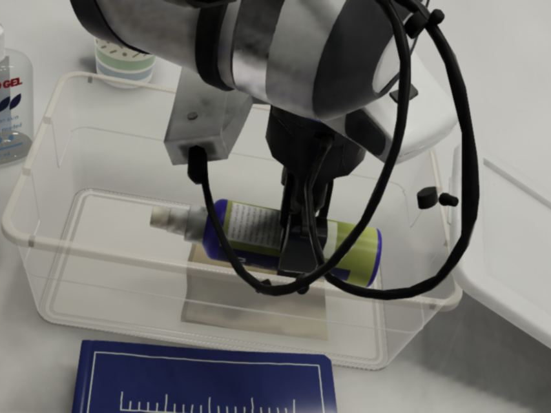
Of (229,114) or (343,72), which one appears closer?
(343,72)

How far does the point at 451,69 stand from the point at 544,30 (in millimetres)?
933

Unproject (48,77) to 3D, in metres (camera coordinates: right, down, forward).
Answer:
(-0.242, -0.137, 0.840)

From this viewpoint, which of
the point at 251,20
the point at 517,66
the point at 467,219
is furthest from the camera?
the point at 517,66

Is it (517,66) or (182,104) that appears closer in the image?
(182,104)

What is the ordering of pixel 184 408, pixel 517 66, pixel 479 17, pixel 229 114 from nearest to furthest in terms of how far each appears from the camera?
pixel 229 114 → pixel 184 408 → pixel 517 66 → pixel 479 17

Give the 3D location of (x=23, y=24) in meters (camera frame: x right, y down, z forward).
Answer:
(-0.287, -0.207, 0.901)

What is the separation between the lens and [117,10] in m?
0.390

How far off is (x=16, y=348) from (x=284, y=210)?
0.227 metres

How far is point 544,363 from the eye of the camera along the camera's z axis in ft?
2.262

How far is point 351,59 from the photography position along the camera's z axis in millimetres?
363

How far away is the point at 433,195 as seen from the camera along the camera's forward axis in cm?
32.6

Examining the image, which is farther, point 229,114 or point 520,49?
point 520,49

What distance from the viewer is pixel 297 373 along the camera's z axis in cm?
57.4

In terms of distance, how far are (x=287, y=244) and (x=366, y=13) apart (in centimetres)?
22.6

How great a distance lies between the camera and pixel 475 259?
58.4cm

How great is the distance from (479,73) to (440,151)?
0.666 feet

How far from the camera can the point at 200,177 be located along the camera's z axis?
463 millimetres

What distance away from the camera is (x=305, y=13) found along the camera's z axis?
0.355m

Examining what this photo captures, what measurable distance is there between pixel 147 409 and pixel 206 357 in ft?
0.195

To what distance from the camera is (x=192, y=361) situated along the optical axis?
1.853ft

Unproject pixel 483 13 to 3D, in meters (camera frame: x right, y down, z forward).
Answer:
(0.309, -0.288, 1.163)

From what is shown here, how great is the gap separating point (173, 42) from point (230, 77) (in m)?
0.033
